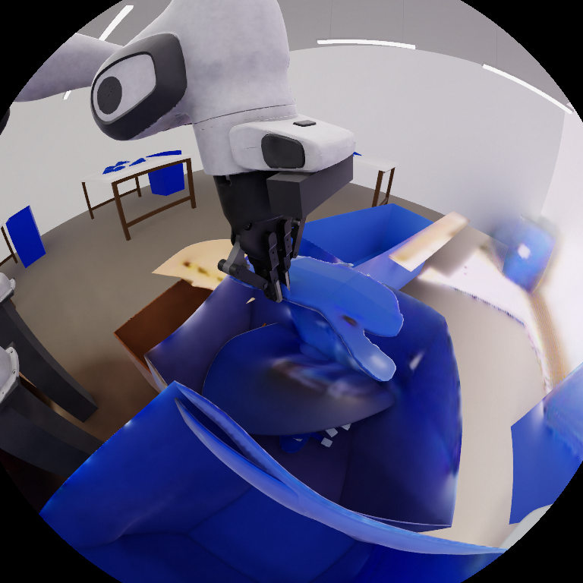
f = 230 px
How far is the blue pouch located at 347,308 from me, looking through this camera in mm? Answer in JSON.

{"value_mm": 293}

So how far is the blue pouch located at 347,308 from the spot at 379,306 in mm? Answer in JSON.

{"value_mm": 63}

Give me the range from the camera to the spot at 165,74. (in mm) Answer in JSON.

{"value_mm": 88}

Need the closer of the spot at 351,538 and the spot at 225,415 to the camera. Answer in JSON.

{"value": "spot at 225,415"}

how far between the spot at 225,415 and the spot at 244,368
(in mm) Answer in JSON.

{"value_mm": 410}

